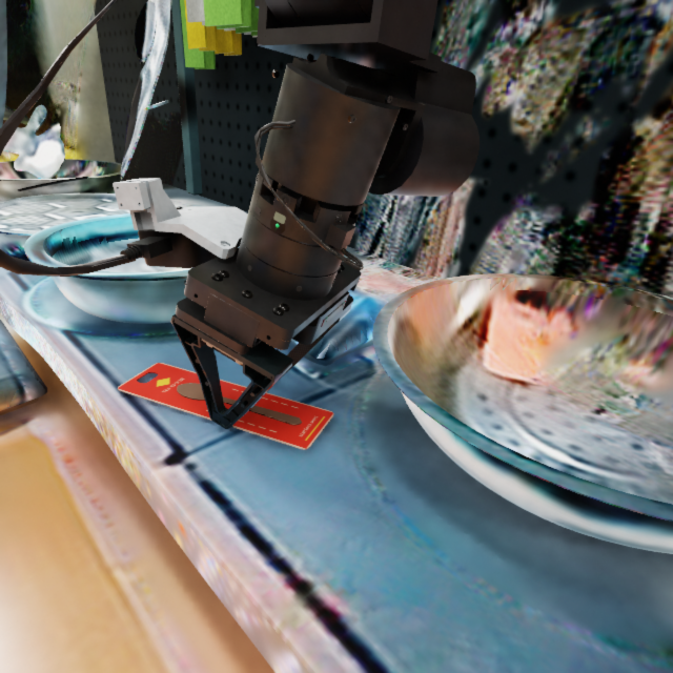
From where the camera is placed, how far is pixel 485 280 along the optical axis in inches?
15.97

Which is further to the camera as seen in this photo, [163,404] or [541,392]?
[541,392]

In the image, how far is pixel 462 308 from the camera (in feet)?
1.313

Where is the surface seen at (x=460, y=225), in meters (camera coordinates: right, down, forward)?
(0.141, -0.126, 0.572)

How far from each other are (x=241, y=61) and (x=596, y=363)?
0.697m

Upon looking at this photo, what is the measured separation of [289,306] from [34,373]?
0.490 meters

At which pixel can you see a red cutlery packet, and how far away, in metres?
[264,421], 0.326 metres

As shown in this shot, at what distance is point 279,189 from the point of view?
242mm

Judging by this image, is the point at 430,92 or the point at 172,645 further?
the point at 172,645

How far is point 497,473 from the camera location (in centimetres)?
22.2

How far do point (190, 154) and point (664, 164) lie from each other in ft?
2.588

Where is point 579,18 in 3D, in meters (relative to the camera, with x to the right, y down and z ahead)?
(0.208, -0.272, 0.430)

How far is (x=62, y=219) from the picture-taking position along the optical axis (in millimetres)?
648

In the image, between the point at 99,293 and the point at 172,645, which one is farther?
the point at 99,293

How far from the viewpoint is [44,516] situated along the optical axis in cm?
47.7

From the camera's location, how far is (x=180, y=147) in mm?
1007

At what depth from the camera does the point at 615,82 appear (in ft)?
1.386

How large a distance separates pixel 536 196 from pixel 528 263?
0.223 ft
